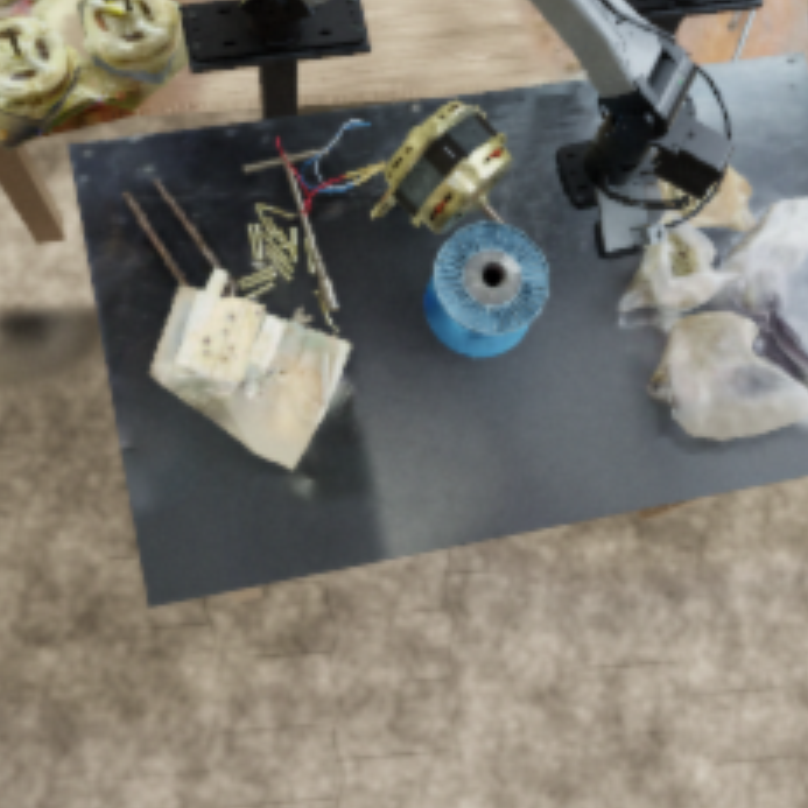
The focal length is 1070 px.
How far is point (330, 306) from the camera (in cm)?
119.0
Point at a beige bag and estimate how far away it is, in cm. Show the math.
Pixel: (715, 393)
Edges: (675, 321), (764, 433)
Size in the image = √((764 − 675)² + (433 − 321)²) = 143 px
True size ≈ 16.2 cm
Depth = focal length × true size ÷ size in the image = 1070 × 16.2 ÷ 143 = 121.2 cm
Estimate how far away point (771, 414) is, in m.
1.21
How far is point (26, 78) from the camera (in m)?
1.36
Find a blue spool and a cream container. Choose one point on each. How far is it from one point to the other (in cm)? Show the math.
Blue spool: at (484, 274), depth ≈ 115.7 cm
Cream container: at (239, 383), depth ≈ 110.2 cm
Offset across the image ≈ 28.0 cm
Depth offset = 115.7 − 110.2 = 5.5 cm
Total distance = √(offset across the image² + depth offset²) = √(28.0² + 5.5²) = 28.5 cm
